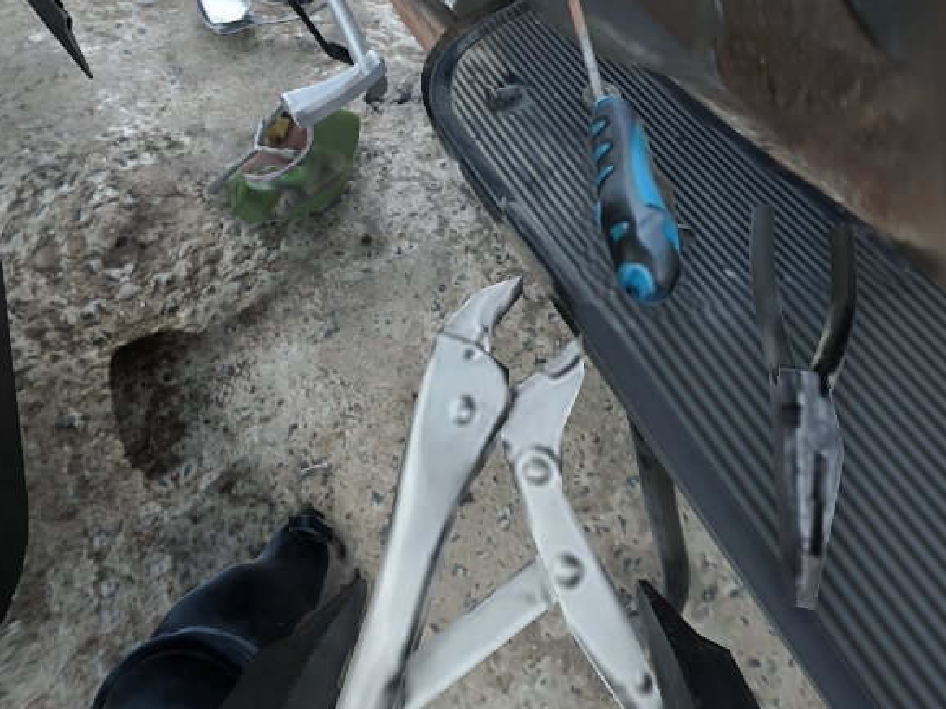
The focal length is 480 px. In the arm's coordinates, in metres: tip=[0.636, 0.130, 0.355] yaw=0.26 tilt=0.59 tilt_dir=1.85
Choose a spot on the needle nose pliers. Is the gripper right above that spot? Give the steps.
Needle nose pliers: pixel (798, 443)
Where the gripper would land: (518, 559)
Error right in the picture: about 0.103 m
Error up in the picture: about 0.042 m
Picture right, in the arm's axes = (cos(yaw), sin(yaw)) = (cos(0.26), sin(0.26)) = (0.966, 0.257)
Picture up, in the arm's axes = (-sin(yaw), cos(yaw)) = (-0.257, 0.966)
Move = error right * picture right + error up * picture up = 0.103 * (0.966, 0.257) + 0.042 * (-0.257, 0.966) = (0.089, 0.067) m
Target = tip + move = (0.636, 0.130) + (0.089, 0.067) = (0.725, 0.197) m
Length of the move = sqrt(0.089^2 + 0.067^2) = 0.111 m
Lined up (within 0.02 m)? 0.111 >= 0.02, so no
